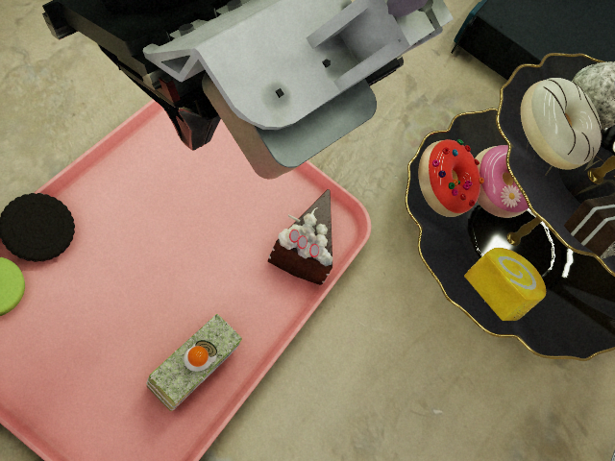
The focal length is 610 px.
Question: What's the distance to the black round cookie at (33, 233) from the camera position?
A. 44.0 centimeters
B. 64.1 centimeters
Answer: A.

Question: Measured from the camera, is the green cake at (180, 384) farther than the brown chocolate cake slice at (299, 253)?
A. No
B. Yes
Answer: A.

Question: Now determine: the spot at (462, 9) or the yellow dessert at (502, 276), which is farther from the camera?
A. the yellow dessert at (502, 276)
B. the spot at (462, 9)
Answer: B.

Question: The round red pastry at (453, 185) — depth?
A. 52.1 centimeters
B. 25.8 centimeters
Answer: A.

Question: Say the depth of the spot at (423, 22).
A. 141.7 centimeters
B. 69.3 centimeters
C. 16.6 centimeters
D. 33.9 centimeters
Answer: C.

